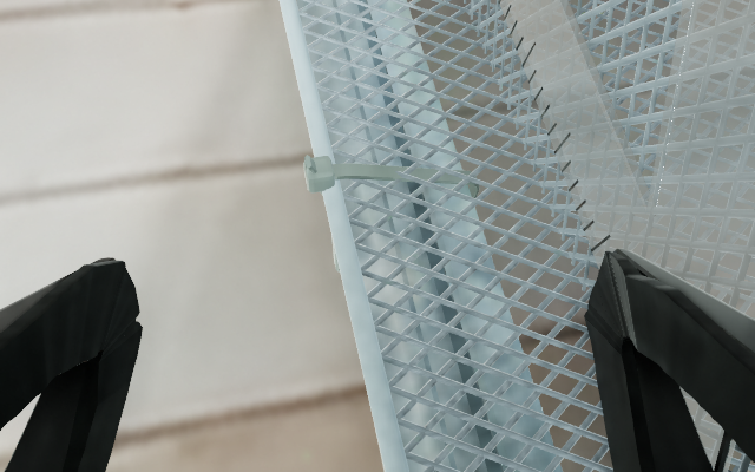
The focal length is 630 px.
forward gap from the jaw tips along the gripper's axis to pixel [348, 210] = 0.034 m.
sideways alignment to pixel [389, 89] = Right: 0.006 m.
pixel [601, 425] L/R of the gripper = Right.
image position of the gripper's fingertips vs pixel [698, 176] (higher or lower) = Lower.
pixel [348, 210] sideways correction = Left: 0.004 m.
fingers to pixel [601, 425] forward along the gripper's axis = 0.019 m.
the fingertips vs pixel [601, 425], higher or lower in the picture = Higher.
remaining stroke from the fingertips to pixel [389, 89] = 0.074 m.
